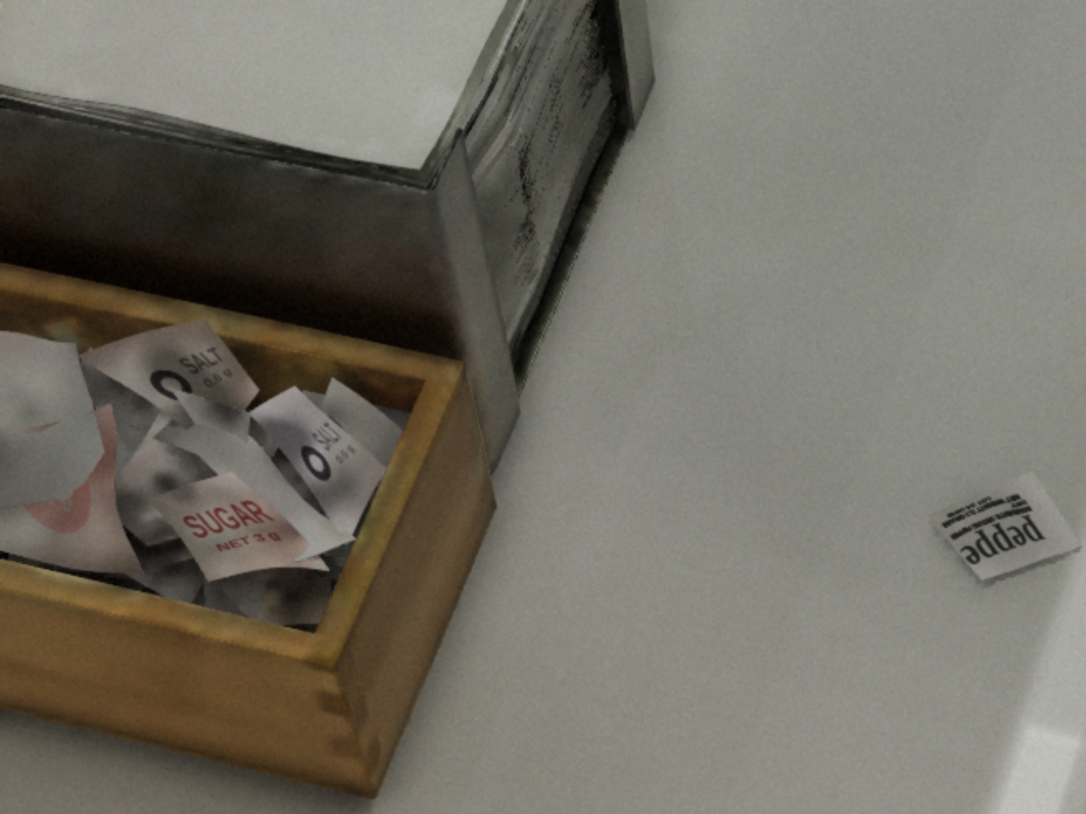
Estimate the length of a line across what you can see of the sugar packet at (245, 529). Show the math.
Actual size ≈ 2.2 cm
Opposite edges: (198, 565), (274, 508)
Size in pixels = sqrt((274 - 198)^2 + (565 - 508)^2) = 95 px
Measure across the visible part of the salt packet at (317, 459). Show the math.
Actual size ≈ 1.6 cm
Opposite edges: (299, 474), (350, 436)
Size in pixels = sqrt((350 - 299)^2 + (474 - 436)^2) = 64 px
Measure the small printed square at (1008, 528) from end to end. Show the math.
Actual size ≈ 2.8 cm
Opposite edges: (956, 550), (1057, 508)
Size in pixels = sqrt((1057 - 956)^2 + (550 - 508)^2) = 109 px
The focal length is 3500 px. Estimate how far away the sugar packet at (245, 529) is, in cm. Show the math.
Depth = focal length * actual size / size in pixels = 3500 * 2.2 / 95 = 81.1 cm
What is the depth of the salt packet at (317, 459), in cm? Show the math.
Depth = focal length * actual size / size in pixels = 3500 * 1.6 / 64 = 87.5 cm
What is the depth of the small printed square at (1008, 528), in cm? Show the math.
Depth = focal length * actual size / size in pixels = 3500 * 2.8 / 109 = 89.9 cm
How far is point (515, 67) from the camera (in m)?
0.854
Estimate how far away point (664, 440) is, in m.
0.895
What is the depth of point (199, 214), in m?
0.840
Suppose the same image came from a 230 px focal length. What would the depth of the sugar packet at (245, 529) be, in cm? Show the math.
Depth = focal length * actual size / size in pixels = 230 * 2.2 / 95 = 5.3 cm
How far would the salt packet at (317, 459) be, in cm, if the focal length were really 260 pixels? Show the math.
Depth = focal length * actual size / size in pixels = 260 * 1.6 / 64 = 6.5 cm
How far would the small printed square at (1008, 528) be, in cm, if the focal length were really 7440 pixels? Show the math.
Depth = focal length * actual size / size in pixels = 7440 * 2.8 / 109 = 191.1 cm
